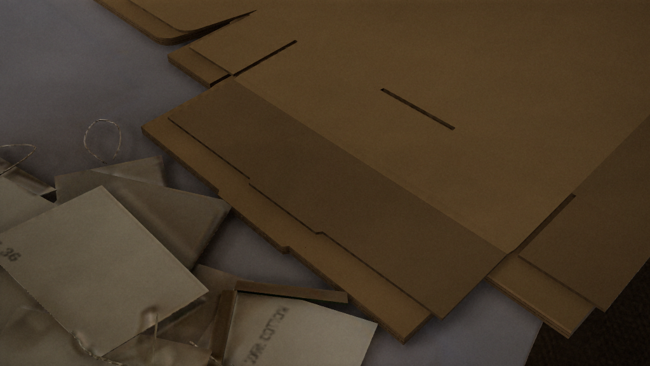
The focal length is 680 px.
Can you tell me whether the surface at (221, 218) or the surface at (448, 57) is closer to the camera? The surface at (221, 218)
Depth check: which is nearer the camera, the brown cardboard blank near (397, 314) or the surface at (490, 44)? The brown cardboard blank near (397, 314)
Depth reading at the surface at (332, 49)? 441 mm
Please tell me the depth of the surface at (291, 136) as seen from the camera. 381 mm
